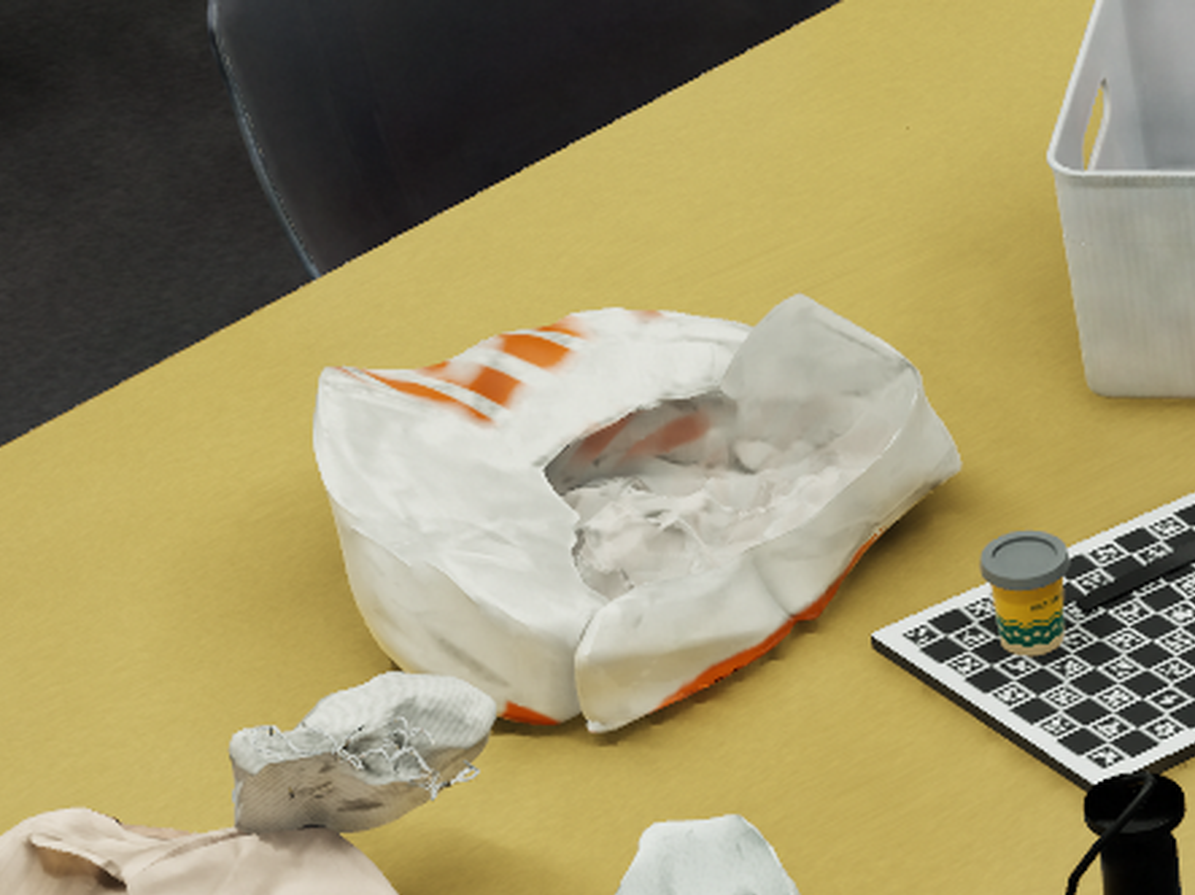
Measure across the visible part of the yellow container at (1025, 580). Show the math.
Physical size: about 6.8 cm
Edges: (1025, 531), (1025, 655)
Apparent size = 655 - 531 = 124 px
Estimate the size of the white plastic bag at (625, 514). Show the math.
Physical size: about 35.7 cm
Edges: (348, 575), (954, 442)
Apparent size = sqrt((954 - 348)^2 + (575 - 442)^2) = 620 px
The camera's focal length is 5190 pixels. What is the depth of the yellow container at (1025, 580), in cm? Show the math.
Depth = focal length * physical size / apparent size = 5190 * 6.8 / 124 = 284.6 cm
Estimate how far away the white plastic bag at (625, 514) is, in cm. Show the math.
Depth = focal length * physical size / apparent size = 5190 * 35.7 / 620 = 298.8 cm
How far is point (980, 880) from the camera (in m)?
2.724
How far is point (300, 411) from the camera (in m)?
3.183
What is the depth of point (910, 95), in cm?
343.8
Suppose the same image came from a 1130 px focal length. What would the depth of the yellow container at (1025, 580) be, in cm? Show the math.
Depth = focal length * physical size / apparent size = 1130 * 6.8 / 124 = 62.0 cm
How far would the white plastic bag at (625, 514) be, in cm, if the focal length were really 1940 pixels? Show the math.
Depth = focal length * physical size / apparent size = 1940 * 35.7 / 620 = 111.7 cm
